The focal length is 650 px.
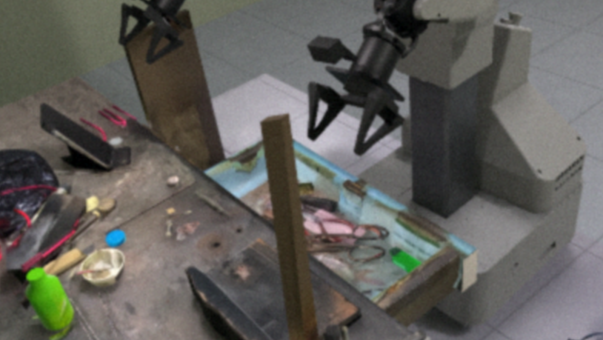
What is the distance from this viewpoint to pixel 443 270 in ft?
3.185

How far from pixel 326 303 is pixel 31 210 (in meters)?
0.574

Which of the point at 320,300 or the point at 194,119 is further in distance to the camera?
the point at 194,119

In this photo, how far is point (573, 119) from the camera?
2.395 meters

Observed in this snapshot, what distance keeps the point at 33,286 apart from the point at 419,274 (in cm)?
54.4

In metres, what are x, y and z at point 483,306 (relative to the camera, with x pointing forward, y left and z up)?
(1.589, -0.448, -0.337)

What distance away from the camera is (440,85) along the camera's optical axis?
1.446m

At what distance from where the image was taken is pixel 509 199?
1.689m

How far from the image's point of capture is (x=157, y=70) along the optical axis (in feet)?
4.963

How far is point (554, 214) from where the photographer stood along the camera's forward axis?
5.464ft

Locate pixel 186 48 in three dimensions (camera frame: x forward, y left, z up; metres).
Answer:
(1.548, 0.272, 0.288)

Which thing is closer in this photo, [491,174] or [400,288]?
[400,288]

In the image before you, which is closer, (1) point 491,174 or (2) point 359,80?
(2) point 359,80

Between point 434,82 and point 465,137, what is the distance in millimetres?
207

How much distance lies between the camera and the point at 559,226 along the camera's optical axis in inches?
67.75

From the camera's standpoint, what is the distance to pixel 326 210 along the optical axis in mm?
1184

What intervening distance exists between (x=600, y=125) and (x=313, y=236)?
5.368 feet
